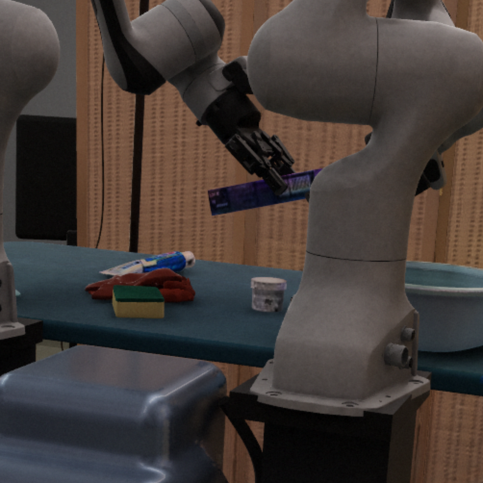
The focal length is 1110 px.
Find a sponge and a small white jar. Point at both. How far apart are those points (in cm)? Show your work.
Sponge: at (148, 304), depth ~ 158.2 cm
Small white jar: at (268, 299), depth ~ 169.1 cm
Difference in the image plane ~ 16.7 cm
Depth difference = 169.1 - 158.2 = 10.9 cm
Distance = sqrt(difference in the image plane**2 + depth difference**2) = sqrt(16.7**2 + 10.9**2) = 19.9 cm
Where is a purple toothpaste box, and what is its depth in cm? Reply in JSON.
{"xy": [238, 193], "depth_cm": 169.1}
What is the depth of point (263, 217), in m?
2.794
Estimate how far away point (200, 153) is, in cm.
282.5
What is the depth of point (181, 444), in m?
1.160
